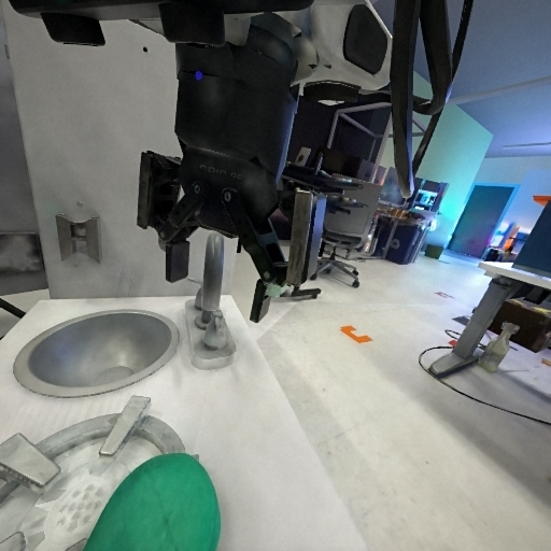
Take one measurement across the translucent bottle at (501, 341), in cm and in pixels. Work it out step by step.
Actual size ≈ 28.1 cm
Edge pixels: (484, 368), (513, 323)
Apparent size = √((513 - 484)² + (368 - 323)²) = 54 px
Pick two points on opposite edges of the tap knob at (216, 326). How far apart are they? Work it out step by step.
Actual size ≈ 5.2 cm
Edge pixels: (212, 349), (220, 310)
Apparent size = √((220 - 212)² + (349 - 310)²) = 40 px
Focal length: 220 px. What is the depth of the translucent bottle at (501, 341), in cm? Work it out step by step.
Depth = focal length · actual size / apparent size = 220 · 28.1 / 54 = 114.5 cm
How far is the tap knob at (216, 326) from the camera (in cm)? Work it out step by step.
Depth = focal length · actual size / apparent size = 220 · 5.2 / 40 = 28.6 cm
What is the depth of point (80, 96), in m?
0.28
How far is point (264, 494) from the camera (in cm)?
17.5
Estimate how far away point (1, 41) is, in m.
0.36
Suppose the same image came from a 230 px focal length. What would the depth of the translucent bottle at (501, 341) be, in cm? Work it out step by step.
Depth = focal length · actual size / apparent size = 230 · 28.1 / 54 = 119.7 cm
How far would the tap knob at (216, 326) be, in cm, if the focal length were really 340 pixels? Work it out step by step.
Depth = focal length · actual size / apparent size = 340 · 5.2 / 40 = 44.2 cm
